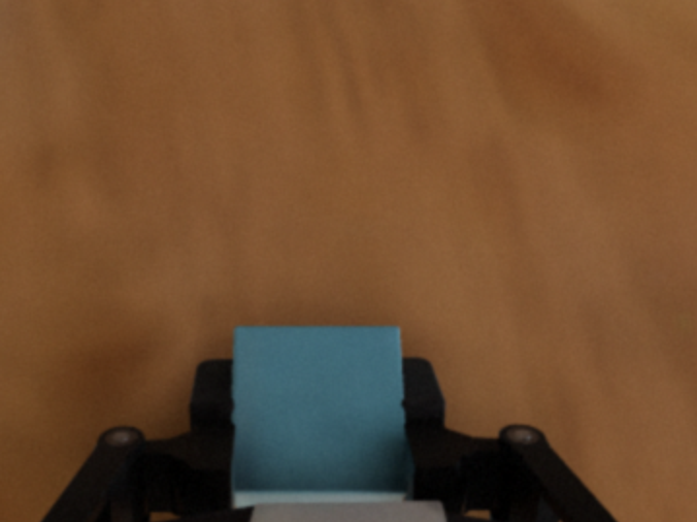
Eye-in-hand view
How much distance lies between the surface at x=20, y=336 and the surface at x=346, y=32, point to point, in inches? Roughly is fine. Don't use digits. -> four inches
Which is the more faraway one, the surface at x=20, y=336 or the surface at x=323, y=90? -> the surface at x=323, y=90
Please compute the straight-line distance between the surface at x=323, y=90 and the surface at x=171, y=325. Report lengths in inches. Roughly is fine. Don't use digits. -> three inches
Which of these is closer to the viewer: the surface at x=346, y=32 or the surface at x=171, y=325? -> the surface at x=171, y=325
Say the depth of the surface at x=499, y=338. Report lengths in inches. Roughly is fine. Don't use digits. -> eight inches
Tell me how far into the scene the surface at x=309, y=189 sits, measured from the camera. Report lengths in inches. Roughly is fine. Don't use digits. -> eight inches
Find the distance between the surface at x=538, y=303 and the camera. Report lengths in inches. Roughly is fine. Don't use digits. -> eight inches
